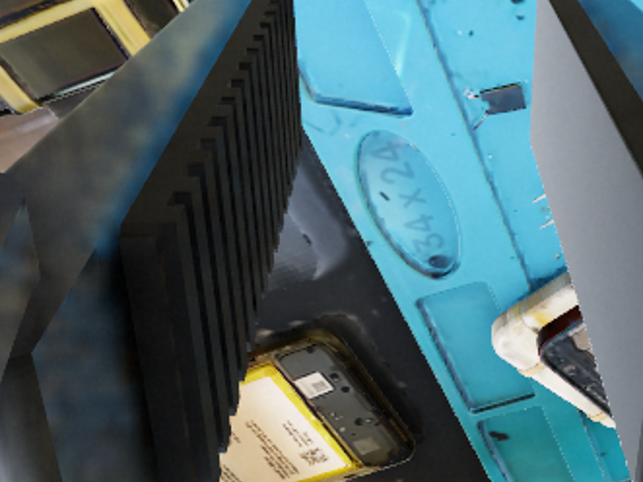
Judge whether the spot at pixel 585,286 lies more than 0.19 meters away from the camera. Answer yes or no.
no
Distance between the spot at pixel 585,286 and the spot at pixel 441,306 please
around 0.236 meters
How far back from the lens is the spot at pixel 441,306?
around 0.313 meters
Depth check: is the spot at pixel 463,459 in front of the spot at pixel 422,74 from the camera's point of view? Answer yes or no.
no
Is distance camera to the spot at pixel 441,8 smaller than 0.1 meters? Answer yes or no.
no
